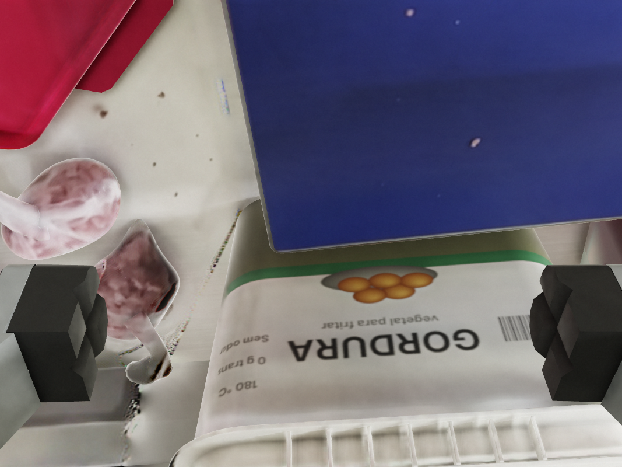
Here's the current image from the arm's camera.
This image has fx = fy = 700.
### Say the depth of pixel (204, 380). Tell me briefly.
The camera's distance to pixel (204, 380) comes out to 0.739 m.

### Given pixel (262, 296) and pixel (386, 34), return the one farther from the camera. Answer in a sentence.
In this photo, of pixel (262, 296) and pixel (386, 34), the more distant one is pixel (262, 296).

### Which one's further back, pixel (259, 145) or pixel (59, 173)? Answer in a sentence.
Between pixel (259, 145) and pixel (59, 173), the object deeper in the scene is pixel (59, 173).

### What's the distance to pixel (295, 230) from the camera position? Tell me briefly.
Pixel (295, 230) is at a depth of 0.469 m.

### How far is pixel (35, 112) from where the picture was taken? Tell me briefly.
The scene depth at pixel (35, 112) is 0.517 m.

### Measure the straight-line distance from pixel (295, 230) to pixel (204, 380). Tell me briefly.
The Euclidean distance from pixel (295, 230) to pixel (204, 380) measures 0.328 m.

